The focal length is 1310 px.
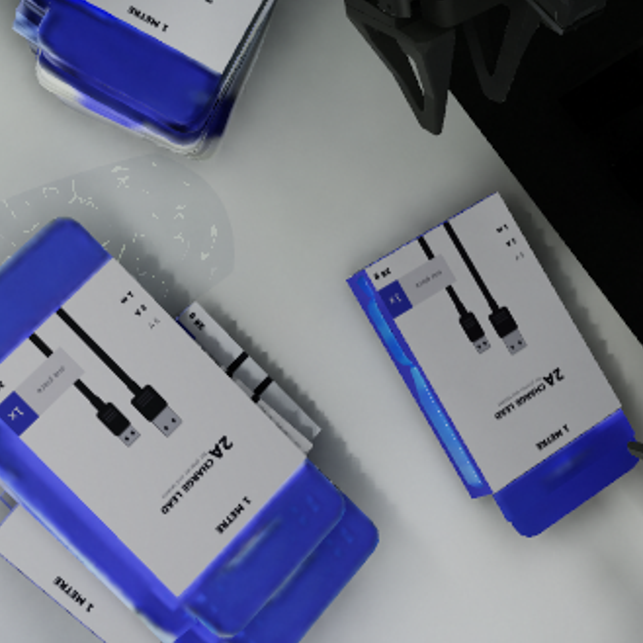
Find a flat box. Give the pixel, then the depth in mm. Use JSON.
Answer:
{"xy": [126, 466], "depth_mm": 683}

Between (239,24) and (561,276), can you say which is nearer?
(239,24)

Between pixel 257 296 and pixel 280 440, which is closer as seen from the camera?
pixel 280 440

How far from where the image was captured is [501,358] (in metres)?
0.787

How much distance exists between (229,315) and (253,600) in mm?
165

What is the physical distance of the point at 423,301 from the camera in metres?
0.776

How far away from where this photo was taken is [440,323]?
0.778m

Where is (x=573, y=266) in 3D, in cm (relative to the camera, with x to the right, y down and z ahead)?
(15.9, -3.5, 83.8)

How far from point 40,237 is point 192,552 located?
0.603ft

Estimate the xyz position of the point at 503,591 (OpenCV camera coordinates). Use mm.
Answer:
(108, 160, 789)

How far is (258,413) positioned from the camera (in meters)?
0.711

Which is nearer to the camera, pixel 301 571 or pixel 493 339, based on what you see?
pixel 301 571

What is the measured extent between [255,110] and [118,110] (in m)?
0.091

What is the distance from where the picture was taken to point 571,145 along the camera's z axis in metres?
1.427

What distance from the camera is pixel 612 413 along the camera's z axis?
0.831 meters

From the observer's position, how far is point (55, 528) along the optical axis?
66.7 centimetres

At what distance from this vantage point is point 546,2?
578mm
